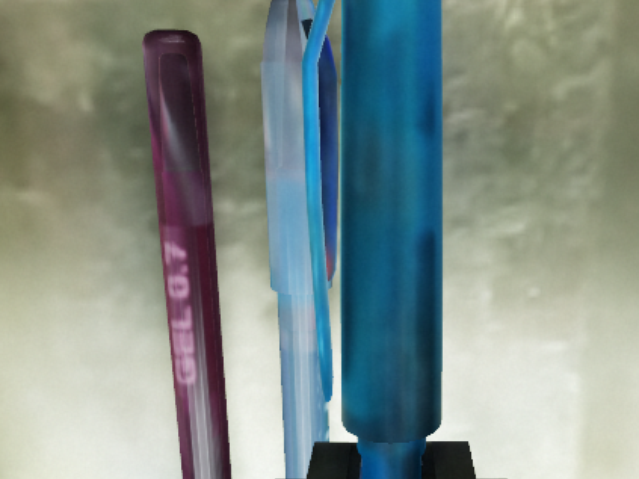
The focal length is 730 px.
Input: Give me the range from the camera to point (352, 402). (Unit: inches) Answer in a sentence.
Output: The distance from the camera to point (352, 402) is 3.5 inches.
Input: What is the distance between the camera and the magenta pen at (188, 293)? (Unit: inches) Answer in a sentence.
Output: The magenta pen at (188, 293) appears at a camera distance of 5.5 inches.
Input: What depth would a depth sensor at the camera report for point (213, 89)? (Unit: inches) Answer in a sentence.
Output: From where the picture was taken, point (213, 89) is about 5.6 inches away.
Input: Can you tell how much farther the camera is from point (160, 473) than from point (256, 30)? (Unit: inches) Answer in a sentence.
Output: How much farther point (160, 473) is than point (256, 30) from the camera: 0.9 inches.
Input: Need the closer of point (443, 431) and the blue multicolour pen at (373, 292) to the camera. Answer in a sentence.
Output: Measured from the camera, the closer of point (443, 431) and the blue multicolour pen at (373, 292) is the blue multicolour pen at (373, 292).
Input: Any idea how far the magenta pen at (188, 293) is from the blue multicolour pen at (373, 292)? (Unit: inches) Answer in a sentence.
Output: Measured in 3D, the distance from the magenta pen at (188, 293) to the blue multicolour pen at (373, 292) is 2.5 inches.
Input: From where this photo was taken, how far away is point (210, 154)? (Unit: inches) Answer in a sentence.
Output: The z-distance from the camera to point (210, 154) is 5.7 inches.
